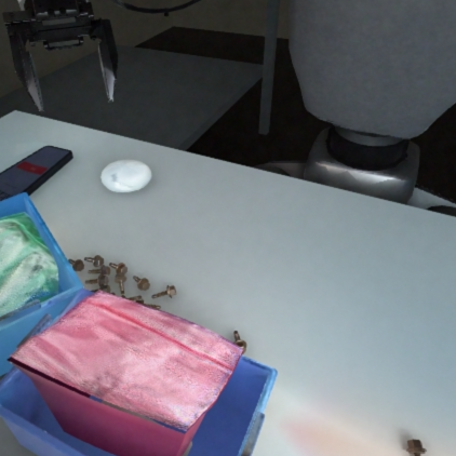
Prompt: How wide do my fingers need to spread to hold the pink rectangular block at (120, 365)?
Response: 10.6 cm

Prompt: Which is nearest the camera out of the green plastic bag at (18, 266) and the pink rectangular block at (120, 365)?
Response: The pink rectangular block

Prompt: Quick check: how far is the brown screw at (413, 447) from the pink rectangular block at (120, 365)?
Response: 17.9 cm

